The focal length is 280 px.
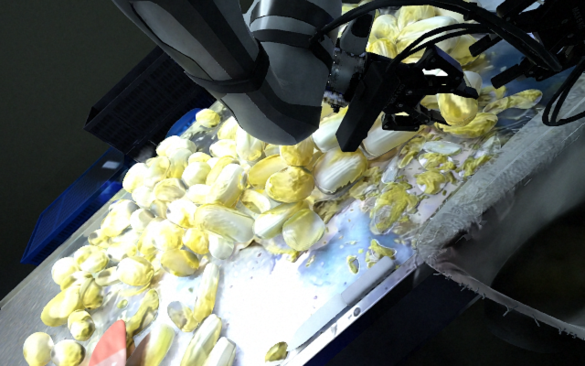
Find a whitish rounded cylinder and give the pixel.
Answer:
(460,116)

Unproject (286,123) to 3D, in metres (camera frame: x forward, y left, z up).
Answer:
(0.265, 0.006, 0.057)

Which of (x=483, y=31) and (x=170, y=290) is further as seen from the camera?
(x=170, y=290)

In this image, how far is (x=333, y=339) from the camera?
0.44 metres

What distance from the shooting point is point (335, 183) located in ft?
1.90

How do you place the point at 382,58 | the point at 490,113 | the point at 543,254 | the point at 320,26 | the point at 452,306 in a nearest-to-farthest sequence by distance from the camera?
the point at 320,26 < the point at 382,58 < the point at 490,113 < the point at 543,254 < the point at 452,306

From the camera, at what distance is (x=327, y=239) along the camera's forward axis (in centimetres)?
56.9

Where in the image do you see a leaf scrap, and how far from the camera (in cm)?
(417, 143), 57.0 cm

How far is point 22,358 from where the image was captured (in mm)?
955

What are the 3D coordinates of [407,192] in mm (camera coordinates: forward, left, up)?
(527, -220, -18)

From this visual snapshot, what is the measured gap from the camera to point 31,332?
1.02 metres

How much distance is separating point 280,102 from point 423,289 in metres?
0.94

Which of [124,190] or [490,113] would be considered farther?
[124,190]

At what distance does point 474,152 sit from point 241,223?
0.50 metres

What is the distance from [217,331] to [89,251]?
703 millimetres

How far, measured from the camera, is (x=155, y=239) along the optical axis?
784 mm

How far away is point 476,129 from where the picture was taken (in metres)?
0.51

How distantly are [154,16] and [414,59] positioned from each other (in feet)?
2.12

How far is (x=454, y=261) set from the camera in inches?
17.43
